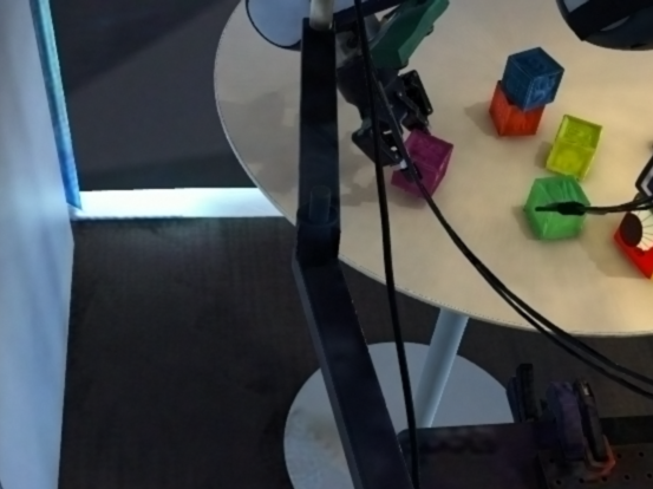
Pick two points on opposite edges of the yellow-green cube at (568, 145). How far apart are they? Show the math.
Physical size: about 5.5 cm
Edge pixels: (554, 140), (595, 154)
Apparent size = sqrt((595 - 554)^2 + (154 - 140)^2) = 43 px
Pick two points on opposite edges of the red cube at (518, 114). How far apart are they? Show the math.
Physical size: about 7.5 cm
Edge pixels: (490, 105), (539, 121)
Apparent size = sqrt((539 - 490)^2 + (121 - 105)^2) = 52 px
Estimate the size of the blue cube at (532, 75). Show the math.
Physical size: about 7.5 cm
Edge pixels: (510, 99), (551, 57)
Apparent size = sqrt((551 - 510)^2 + (99 - 57)^2) = 59 px
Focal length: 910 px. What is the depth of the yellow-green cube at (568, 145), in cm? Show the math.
Distance = focal length * physical size / apparent size = 910 * 5.5 / 43 = 116.4 cm
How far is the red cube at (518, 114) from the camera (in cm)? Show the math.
Distance = focal length * physical size / apparent size = 910 * 7.5 / 52 = 131.2 cm
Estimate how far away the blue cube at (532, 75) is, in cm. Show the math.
Distance = focal length * physical size / apparent size = 910 * 7.5 / 59 = 115.7 cm
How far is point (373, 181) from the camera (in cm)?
117.1
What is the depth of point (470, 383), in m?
2.276
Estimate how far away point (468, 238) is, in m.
1.123
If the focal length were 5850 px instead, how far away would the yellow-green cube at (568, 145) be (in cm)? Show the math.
Distance = focal length * physical size / apparent size = 5850 * 5.5 / 43 = 748.3 cm
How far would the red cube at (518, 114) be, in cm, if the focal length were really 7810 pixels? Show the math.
Distance = focal length * physical size / apparent size = 7810 * 7.5 / 52 = 1126.4 cm
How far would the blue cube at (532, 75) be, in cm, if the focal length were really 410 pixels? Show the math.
Distance = focal length * physical size / apparent size = 410 * 7.5 / 59 = 52.1 cm
